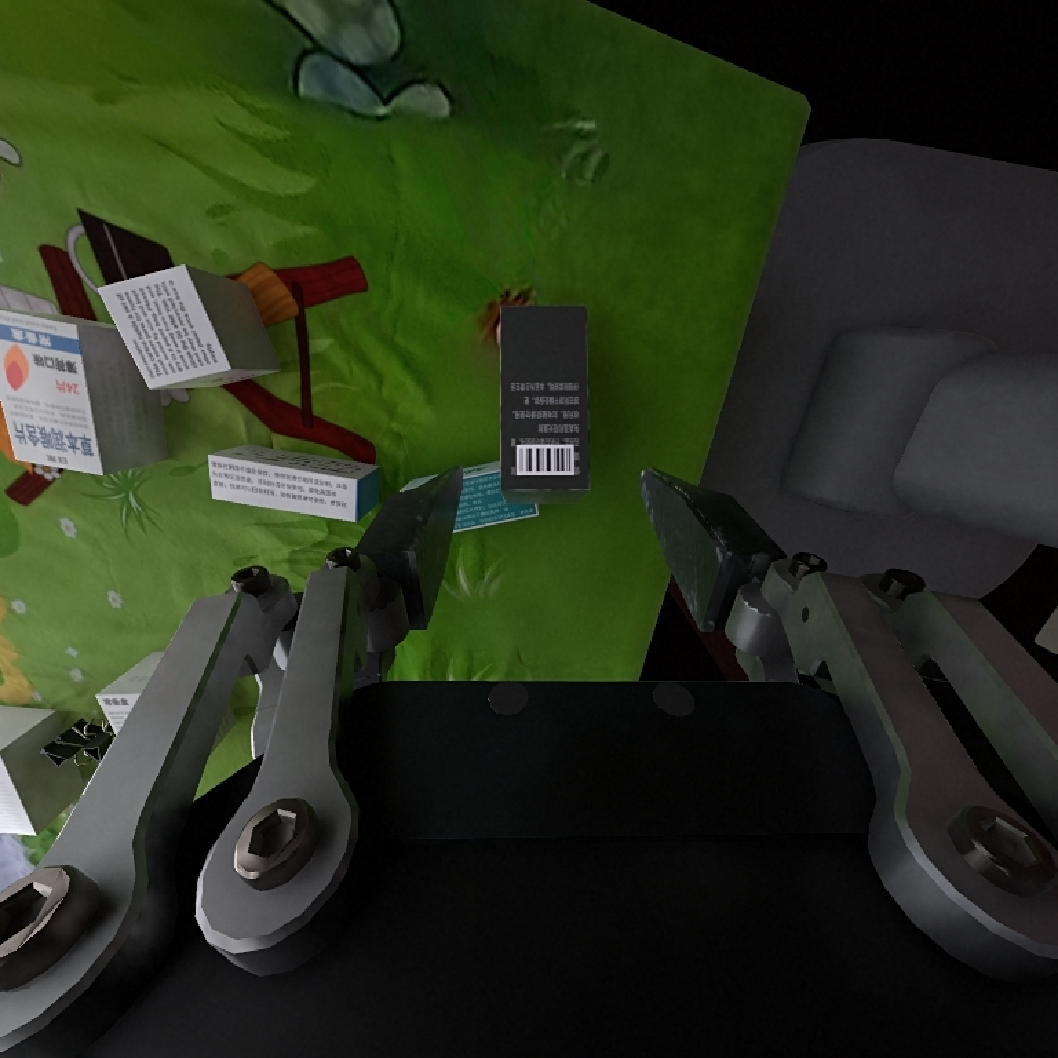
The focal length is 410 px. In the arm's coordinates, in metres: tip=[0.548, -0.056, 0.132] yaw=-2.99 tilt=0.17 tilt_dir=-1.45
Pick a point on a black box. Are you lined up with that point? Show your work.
Black box: pixel (551, 438)
Spot straight below the gripper: (547, 455)
Gap right in the picture ≈ 0.002 m
Gap up in the picture ≈ 0.007 m
Picture right, in the arm's axes = (cos(yaw), sin(yaw)) = (cos(-2.99), sin(-2.99)) = (-0.989, -0.151)
Picture up, in the arm's axes = (-sin(yaw), cos(yaw)) = (0.151, -0.989)
Move = gap right · picture right + gap up · picture up = 0.002 · (-0.989, -0.151) + 0.007 · (0.151, -0.989) = (-0.001, -0.007) m
Target = tip + move = (0.548, -0.056) + (-0.001, -0.007) = (0.547, -0.063) m
Distance to move = √((-0.001)² + (-0.007)²) = 0.007 m
Lined up (within 0.02 m)? 0.007 < 0.02, so yes
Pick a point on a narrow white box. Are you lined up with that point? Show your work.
Narrow white box: pixel (312, 495)
Spot straight below the gripper: (547, 455)
Gap right in the picture ≈ -0.115 m
Gap up in the picture ≈ -0.026 m
Picture right, in the arm's axes = (cos(yaw), sin(yaw)) = (cos(-2.99), sin(-2.99)) = (-0.989, -0.151)
Picture up, in the arm's axes = (-sin(yaw), cos(yaw)) = (0.151, -0.989)
Move = gap right · picture right + gap up · picture up = -0.115 · (-0.989, -0.151) + (-0.026) · (0.151, -0.989) = (0.110, 0.043) m
Target = tip + move = (0.548, -0.056) + (0.110, 0.043) = (0.658, -0.013) m
Distance to move = √(0.110² + 0.043²) = 0.118 m
Lined up (within 0.02 m)? 0.118 ≥ 0.02, so no
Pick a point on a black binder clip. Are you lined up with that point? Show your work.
Black binder clip: pixel (54, 751)
Spot straight below the gripper: (547, 455)
Gap right in the picture ≈ -0.328 m
Gap up in the picture ≈ -0.210 m
Picture right, in the arm's axes = (cos(yaw), sin(yaw)) = (cos(-2.99), sin(-2.99)) = (-0.989, -0.151)
Picture up, in the arm's axes = (-sin(yaw), cos(yaw)) = (0.151, -0.989)
Move = gap right · picture right + gap up · picture up = -0.328 · (-0.989, -0.151) + (-0.210) · (0.151, -0.989) = (0.293, 0.257) m
Target = tip + move = (0.548, -0.056) + (0.293, 0.257) = (0.841, 0.201) m
Distance to move = √(0.293² + 0.257²) = 0.390 m
Lined up (within 0.02 m)? 0.390 ≥ 0.02, so no
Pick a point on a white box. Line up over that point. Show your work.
White box: pixel (166, 335)
Spot straight below the gripper: (547, 455)
Gap right in the picture ≈ -0.160 m
Gap up in the picture ≈ 0.046 m
Picture right, in the arm's axes = (cos(yaw), sin(yaw)) = (cos(-2.99), sin(-2.99)) = (-0.989, -0.151)
Picture up, in the arm's axes = (-sin(yaw), cos(yaw)) = (0.151, -0.989)
Move = gap right · picture right + gap up · picture up = -0.160 · (-0.989, -0.151) + 0.046 · (0.151, -0.989) = (0.165, -0.021) m
Target = tip + move = (0.548, -0.056) + (0.165, -0.021) = (0.713, -0.077) m
Distance to move = √(0.165² + (-0.021)²) = 0.166 m
Already lined up (within 0.02 m)? 0.166 ≥ 0.02, so no
